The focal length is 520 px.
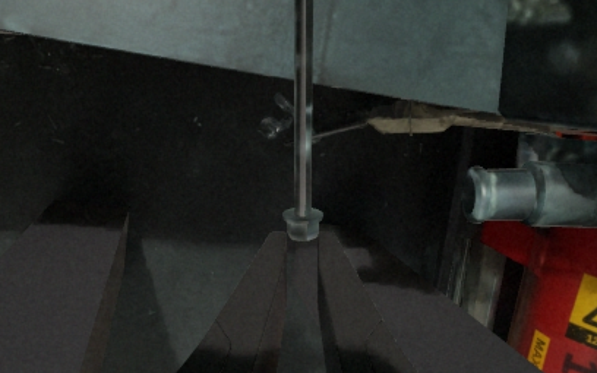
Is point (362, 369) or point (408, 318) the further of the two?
point (408, 318)

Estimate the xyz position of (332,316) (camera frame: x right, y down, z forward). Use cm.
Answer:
(0.7, 2.7, 10.7)

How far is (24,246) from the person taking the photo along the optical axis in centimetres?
75.5

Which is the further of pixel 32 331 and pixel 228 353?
pixel 32 331

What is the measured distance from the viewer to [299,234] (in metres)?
0.13

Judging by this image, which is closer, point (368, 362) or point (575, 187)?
point (368, 362)

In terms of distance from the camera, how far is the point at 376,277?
85.0 cm

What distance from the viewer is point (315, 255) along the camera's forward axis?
1022 millimetres

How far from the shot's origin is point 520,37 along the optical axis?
0.23 m

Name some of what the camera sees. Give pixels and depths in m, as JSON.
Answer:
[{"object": "grey engine component", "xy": [587, 189], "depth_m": 0.216}, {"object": "long silver bolt", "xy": [297, 218], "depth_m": 0.130}]

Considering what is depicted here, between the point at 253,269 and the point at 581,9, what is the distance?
163mm

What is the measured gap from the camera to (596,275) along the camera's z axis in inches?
31.94

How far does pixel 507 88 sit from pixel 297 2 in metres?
0.16

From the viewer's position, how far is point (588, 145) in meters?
0.23

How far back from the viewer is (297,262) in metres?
1.14

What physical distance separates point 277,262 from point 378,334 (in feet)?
0.10

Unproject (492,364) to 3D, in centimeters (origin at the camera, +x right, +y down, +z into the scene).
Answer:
(22.5, 20.8, 59.1)

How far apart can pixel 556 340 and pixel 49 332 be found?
2.547ft
